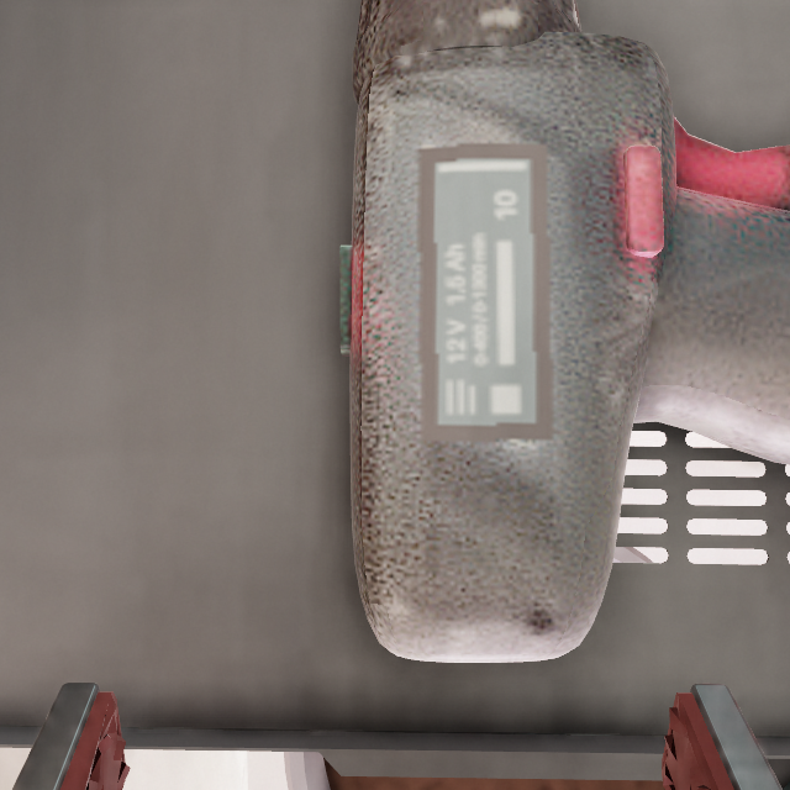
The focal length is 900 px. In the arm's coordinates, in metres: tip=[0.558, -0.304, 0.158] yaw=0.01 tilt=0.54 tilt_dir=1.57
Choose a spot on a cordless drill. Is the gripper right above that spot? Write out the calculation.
Cordless drill: at (474, 528)
Where the gripper would land: (385, 635)
Offset right in the image ≈ 0.015 m
Offset up in the image ≈ 0.028 m
Image right, in the arm's axes = (cos(yaw), sin(yaw)) = (cos(0.01), sin(0.01)) = (1.000, 0.010)
Image up, in the arm's axes = (-sin(yaw), cos(yaw)) = (-0.010, 1.000)
Move = offset right × image right + offset up × image up = 0.015 × (1.000, 0.010) + 0.028 × (-0.010, 1.000) = (0.015, 0.028) m
Goal = tip + move = (0.558, -0.304) + (0.015, 0.028) = (0.573, -0.276) m
Distance to move = √(0.015² + 0.028²) = 0.032 m
Lined up (within 0.02 m)? 0.032 ≥ 0.02, so no
